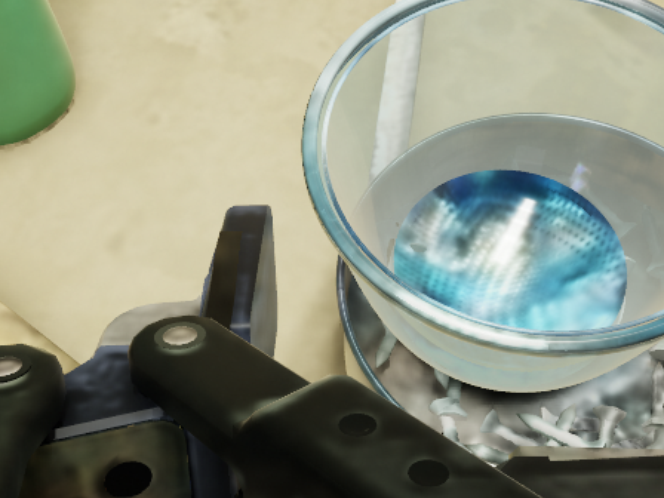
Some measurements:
### Estimate the camera's range to point 454,463.
(A) 0.085 meters (B) 0.148 meters
A

### Estimate the camera's range to the clear cup at pixel 495,141.
(A) 0.213 meters (B) 0.430 meters
A

### Estimate the camera's range to point 614,236.
(A) 0.206 meters (B) 0.144 meters (C) 0.296 meters
A

### Estimate the camera's range to point 334,240.
(A) 0.093 meters (B) 0.160 meters
B

### Estimate the camera's range to point 174,313.
(A) 0.218 meters (B) 0.127 meters
B

### Estimate the camera's range to point 188,249.
(A) 0.243 meters (B) 1.091 meters (C) 0.115 meters (D) 0.515 meters
A

### which one closer to camera, point 103,341 or point 15,67?
(A) point 103,341 (B) point 15,67
A

### Estimate, in the real 3D scene, the distance from point 15,67 to the clear cup at pixel 495,141.
(A) 0.119 meters (B) 0.260 meters
A

